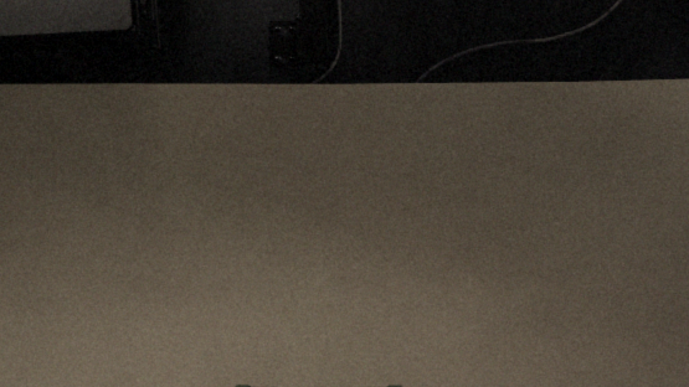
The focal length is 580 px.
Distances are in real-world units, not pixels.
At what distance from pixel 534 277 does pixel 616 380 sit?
61 millimetres

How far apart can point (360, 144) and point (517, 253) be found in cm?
8.4

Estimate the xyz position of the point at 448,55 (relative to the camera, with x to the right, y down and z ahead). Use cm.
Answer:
(17.3, -23.1, 99.8)

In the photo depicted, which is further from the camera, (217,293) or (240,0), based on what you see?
(240,0)

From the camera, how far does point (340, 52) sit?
3.235ft

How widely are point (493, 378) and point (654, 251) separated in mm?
91

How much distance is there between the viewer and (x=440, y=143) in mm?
257

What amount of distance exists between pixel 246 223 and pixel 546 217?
13.2 cm

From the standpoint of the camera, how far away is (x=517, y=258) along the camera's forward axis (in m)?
0.263

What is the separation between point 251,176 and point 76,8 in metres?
0.461

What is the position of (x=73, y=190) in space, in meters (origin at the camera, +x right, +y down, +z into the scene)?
(-0.118, -0.001, 0.248)

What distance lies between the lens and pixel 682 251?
267mm

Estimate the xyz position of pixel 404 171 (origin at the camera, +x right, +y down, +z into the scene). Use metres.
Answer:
(0.026, -0.009, 0.256)

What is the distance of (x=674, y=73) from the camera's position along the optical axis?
3.362ft

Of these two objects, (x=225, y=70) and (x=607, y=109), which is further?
(x=225, y=70)

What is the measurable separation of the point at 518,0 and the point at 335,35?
307 millimetres

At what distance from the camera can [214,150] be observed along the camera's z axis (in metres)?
0.250

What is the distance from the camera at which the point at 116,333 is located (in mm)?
254

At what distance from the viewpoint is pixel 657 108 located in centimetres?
26.1

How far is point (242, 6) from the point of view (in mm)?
970

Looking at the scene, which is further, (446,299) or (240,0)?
(240,0)
